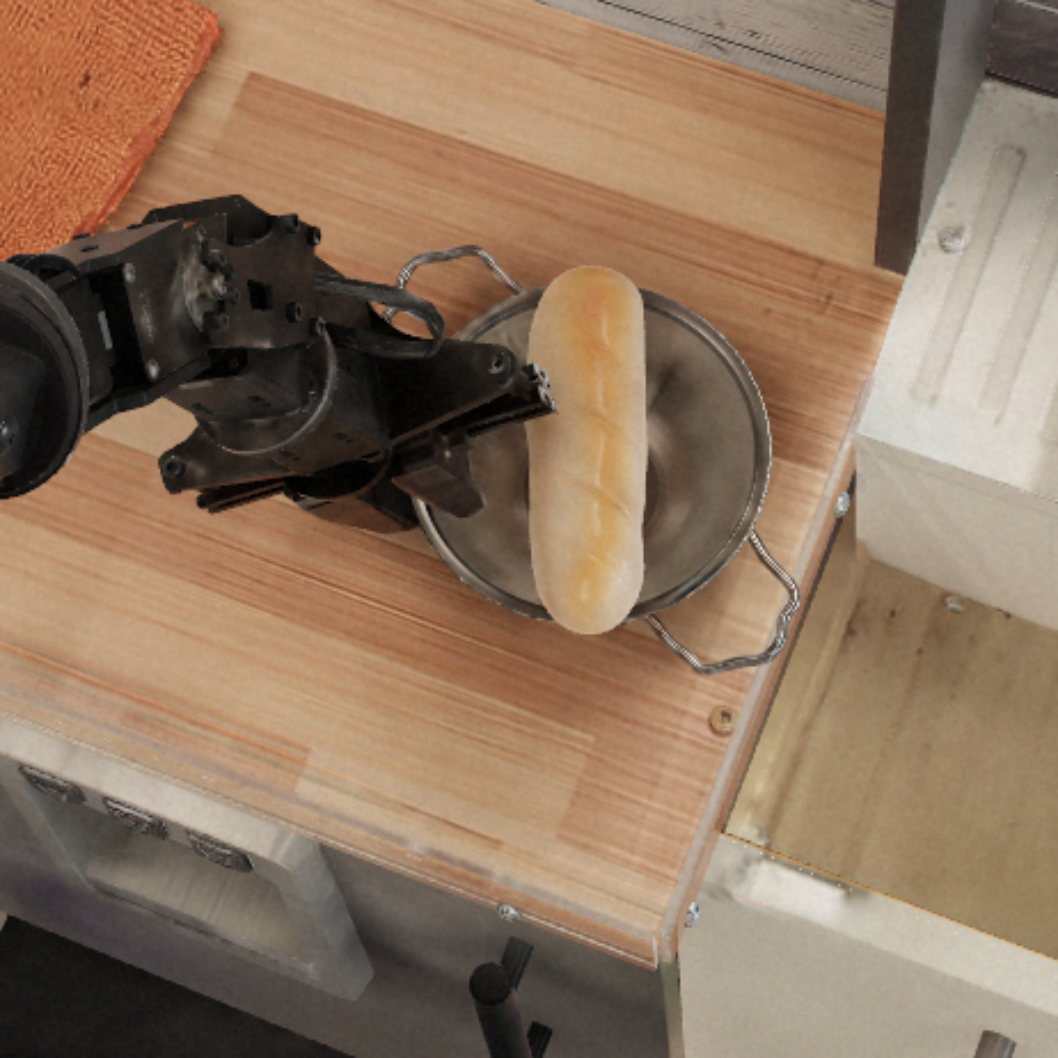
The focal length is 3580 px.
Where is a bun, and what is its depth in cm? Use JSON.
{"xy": [594, 353], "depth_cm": 93.5}
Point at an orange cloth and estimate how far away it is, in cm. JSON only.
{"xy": [3, 104], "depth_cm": 104.4}
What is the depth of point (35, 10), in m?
1.056
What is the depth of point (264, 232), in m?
0.854
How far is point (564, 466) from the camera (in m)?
0.921
